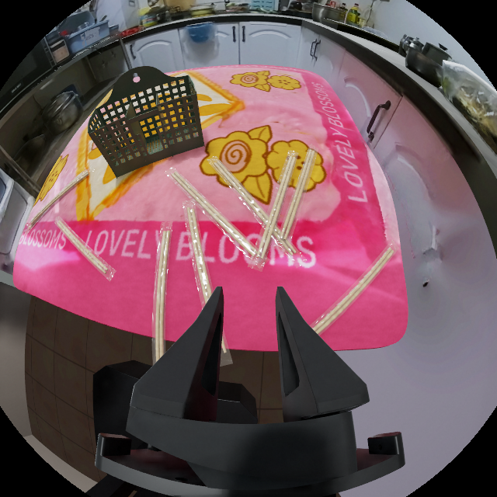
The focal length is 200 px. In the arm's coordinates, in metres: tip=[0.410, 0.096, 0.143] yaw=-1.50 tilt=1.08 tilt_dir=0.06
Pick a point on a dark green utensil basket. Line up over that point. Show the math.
Dark green utensil basket: at (153, 76)
Where the gripper would land: (248, 309)
Error right in the picture ≈ -0.163 m
Error up in the picture ≈ 0.340 m
Picture right, in the arm's axes = (cos(yaw), sin(yaw)) = (cos(-1.50), sin(-1.50)) = (0.071, -0.997)
Picture up, in the arm's axes = (-sin(yaw), cos(yaw)) = (0.997, 0.071)
Move = error right × picture right + error up × picture up = -0.163 × (0.071, -0.997) + 0.340 × (0.997, 0.071) = (0.327, 0.187) m
Target = tip + move = (0.410, 0.096) + (0.327, 0.187) = (0.737, 0.283) m
Length of the move = √(0.327² + 0.187²) = 0.377 m
Lined up already (within 0.02 m)? 0.377 ≥ 0.02, so no
